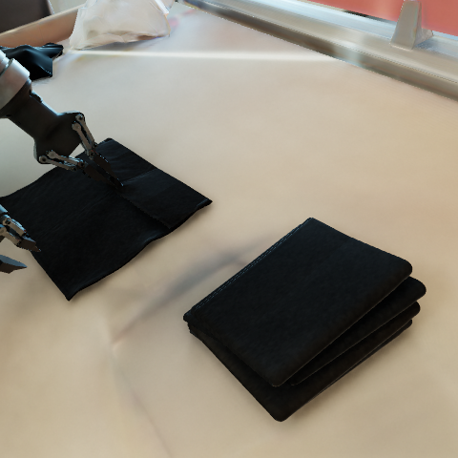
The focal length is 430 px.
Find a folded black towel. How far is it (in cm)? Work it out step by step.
Location: (258, 302)
Endpoints: (230, 350), (362, 241)
Size in pixels = √((362 − 230)² + (350 − 241)²) = 171 px
Real size ≈ 17.0 cm
Depth = focal length × real size ÷ size in pixels = 430 × 17.0 ÷ 171 = 42.7 cm
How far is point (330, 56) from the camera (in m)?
0.96
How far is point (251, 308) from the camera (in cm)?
42.7
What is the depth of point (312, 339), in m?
0.36
